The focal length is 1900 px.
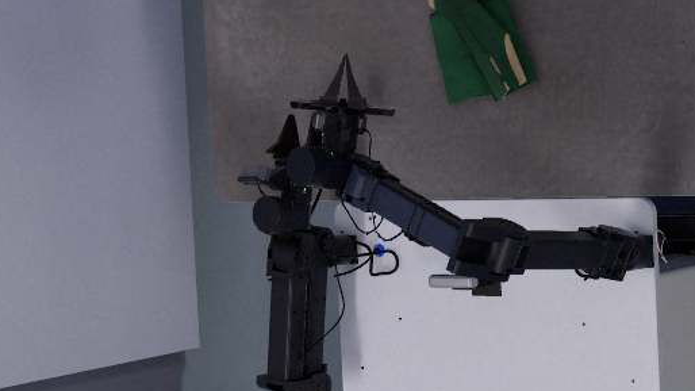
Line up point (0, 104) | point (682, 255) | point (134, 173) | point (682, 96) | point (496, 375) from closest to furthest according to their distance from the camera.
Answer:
point (682, 96) < point (496, 375) < point (682, 255) < point (0, 104) < point (134, 173)

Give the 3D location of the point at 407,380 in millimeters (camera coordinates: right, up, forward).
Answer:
(111, -341, 3502)

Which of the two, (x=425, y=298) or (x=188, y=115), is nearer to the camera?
(x=425, y=298)

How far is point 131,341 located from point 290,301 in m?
1.266

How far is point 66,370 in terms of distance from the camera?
4.400 m

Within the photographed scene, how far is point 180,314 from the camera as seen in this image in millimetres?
4731

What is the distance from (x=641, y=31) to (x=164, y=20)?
70.32 inches

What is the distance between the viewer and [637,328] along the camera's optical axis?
3223mm

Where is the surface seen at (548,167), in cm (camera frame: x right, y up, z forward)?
(34.9, 4.9, 331.0)

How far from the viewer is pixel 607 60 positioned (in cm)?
322.9

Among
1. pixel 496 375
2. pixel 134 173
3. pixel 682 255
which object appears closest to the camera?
pixel 496 375

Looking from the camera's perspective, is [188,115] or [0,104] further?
[188,115]

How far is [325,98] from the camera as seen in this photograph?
3.051 m

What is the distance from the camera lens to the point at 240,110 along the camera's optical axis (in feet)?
12.134

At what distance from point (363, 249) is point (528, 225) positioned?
357 millimetres

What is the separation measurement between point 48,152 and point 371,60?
1.131 meters

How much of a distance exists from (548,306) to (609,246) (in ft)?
0.872

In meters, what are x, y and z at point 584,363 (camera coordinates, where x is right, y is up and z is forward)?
(0.410, -0.289, 3.286)

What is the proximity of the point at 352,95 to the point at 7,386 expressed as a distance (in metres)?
1.538

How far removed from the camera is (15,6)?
428.1 cm

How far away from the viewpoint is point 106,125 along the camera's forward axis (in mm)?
4520

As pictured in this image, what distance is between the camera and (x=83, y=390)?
14.765ft

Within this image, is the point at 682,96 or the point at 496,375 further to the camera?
the point at 496,375
